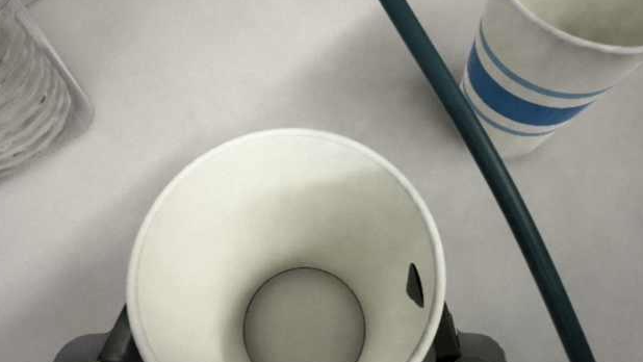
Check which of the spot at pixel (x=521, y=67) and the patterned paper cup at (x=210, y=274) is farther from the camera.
spot at pixel (x=521, y=67)

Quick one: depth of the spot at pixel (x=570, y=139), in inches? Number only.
11

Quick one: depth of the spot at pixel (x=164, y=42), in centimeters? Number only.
33

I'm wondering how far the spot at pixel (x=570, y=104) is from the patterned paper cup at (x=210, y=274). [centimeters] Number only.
19

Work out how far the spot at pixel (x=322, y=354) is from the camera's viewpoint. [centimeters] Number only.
21

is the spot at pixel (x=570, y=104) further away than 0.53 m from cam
no

